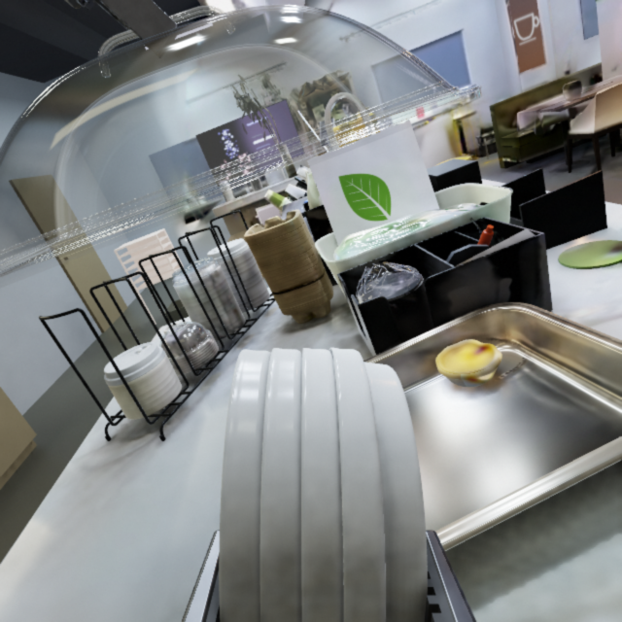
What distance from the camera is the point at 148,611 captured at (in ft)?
1.173

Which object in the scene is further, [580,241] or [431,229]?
[580,241]

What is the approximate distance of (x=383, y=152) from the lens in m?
0.795

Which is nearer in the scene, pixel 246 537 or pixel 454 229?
pixel 246 537

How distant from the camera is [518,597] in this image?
0.271 meters

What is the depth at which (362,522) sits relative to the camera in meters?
0.089

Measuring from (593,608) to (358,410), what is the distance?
26.6cm

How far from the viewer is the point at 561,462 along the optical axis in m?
0.344

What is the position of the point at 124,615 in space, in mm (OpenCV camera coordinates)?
(-159, 261, 362)

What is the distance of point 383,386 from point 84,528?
517 mm

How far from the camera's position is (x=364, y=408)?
0.102m

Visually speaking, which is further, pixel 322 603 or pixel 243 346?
pixel 243 346

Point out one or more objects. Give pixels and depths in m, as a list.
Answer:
- black wire rack (41, 318): 0.549 m
- clear dome tray cover (345, 81): 0.252 m
- white cup lid (242, 403): 0.104 m
- yellow egg tart (473, 368): 0.453 m

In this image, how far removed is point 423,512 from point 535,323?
0.437 meters

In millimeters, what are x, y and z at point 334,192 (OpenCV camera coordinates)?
(45, -225, 806)

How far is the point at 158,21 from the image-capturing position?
0.985 feet

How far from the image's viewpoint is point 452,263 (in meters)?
0.537

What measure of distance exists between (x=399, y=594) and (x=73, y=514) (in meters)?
0.556
